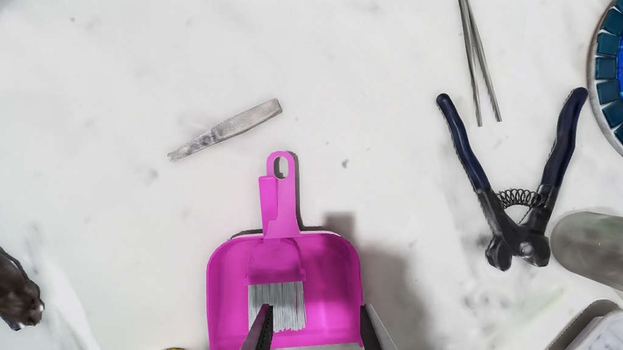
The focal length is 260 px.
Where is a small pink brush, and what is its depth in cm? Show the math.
Position in the image: (278, 252)
Opposite edges: (248, 285), (302, 285)
Apparent span = 302 - 248 = 54 px
True span ≈ 4.6 cm
Depth = focal length * true span / apparent span = 260 * 4.6 / 54 = 22.1 cm
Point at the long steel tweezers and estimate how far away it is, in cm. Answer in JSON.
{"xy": [469, 19], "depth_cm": 22.8}
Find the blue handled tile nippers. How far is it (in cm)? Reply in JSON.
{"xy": [522, 239], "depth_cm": 23.3}
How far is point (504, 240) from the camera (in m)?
0.232
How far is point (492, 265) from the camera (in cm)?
23.8
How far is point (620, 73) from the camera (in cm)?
23.6
